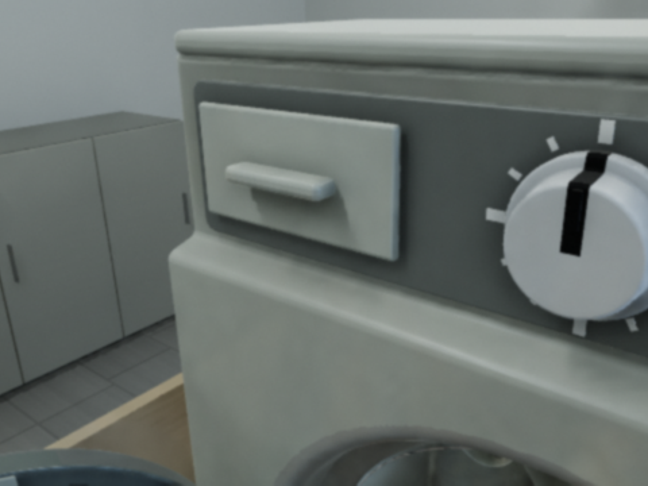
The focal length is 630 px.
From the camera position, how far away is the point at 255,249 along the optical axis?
0.28m

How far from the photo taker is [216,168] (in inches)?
10.69

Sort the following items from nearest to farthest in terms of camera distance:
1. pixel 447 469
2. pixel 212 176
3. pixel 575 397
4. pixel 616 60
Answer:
pixel 616 60 < pixel 575 397 < pixel 212 176 < pixel 447 469

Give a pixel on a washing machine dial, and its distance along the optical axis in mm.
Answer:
(598, 226), 160 mm

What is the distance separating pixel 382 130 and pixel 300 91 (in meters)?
0.04

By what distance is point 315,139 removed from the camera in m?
0.23

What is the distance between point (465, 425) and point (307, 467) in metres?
0.09

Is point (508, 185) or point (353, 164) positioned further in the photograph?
point (353, 164)

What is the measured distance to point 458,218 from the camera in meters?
0.21

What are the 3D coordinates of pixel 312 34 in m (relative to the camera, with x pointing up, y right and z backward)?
(0.075, -0.004, -0.226)

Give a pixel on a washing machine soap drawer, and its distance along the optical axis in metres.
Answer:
(303,155), 0.237 metres

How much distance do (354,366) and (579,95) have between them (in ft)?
0.41

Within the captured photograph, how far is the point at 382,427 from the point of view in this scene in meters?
0.24

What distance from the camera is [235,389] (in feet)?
0.96

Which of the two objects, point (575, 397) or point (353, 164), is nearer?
point (575, 397)

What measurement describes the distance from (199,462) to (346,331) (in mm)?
151

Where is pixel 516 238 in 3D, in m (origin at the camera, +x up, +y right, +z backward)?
(0.001, 0.054, -0.176)

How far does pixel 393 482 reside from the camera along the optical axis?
366 millimetres

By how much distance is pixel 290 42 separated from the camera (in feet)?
0.76
